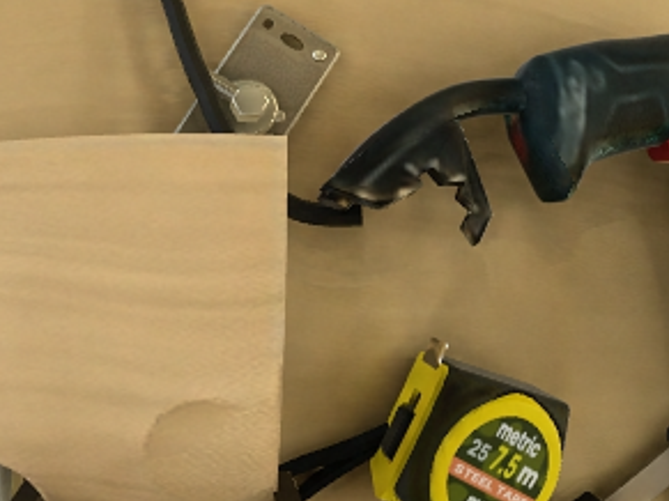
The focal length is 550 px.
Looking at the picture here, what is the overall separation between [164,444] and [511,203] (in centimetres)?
16.9

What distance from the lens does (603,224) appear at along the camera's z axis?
24.0 cm

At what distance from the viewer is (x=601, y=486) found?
9.86 inches

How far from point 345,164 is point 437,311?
0.271 ft

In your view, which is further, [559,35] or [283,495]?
[559,35]

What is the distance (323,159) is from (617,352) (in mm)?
168

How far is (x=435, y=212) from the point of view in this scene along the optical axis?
218mm

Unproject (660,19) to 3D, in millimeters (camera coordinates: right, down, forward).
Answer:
(179, -126, 248)

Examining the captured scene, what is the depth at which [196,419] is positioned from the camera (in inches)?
4.93

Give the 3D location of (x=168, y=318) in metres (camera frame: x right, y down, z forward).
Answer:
(-0.038, 0.015, 0.123)

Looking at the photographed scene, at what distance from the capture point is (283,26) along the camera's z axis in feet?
0.65

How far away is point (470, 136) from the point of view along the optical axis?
0.22 metres

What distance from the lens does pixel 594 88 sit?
0.582 feet

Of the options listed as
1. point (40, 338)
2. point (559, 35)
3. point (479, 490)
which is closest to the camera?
point (40, 338)

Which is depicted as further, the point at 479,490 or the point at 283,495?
the point at 479,490

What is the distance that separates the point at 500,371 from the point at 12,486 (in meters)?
0.20

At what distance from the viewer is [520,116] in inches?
7.26
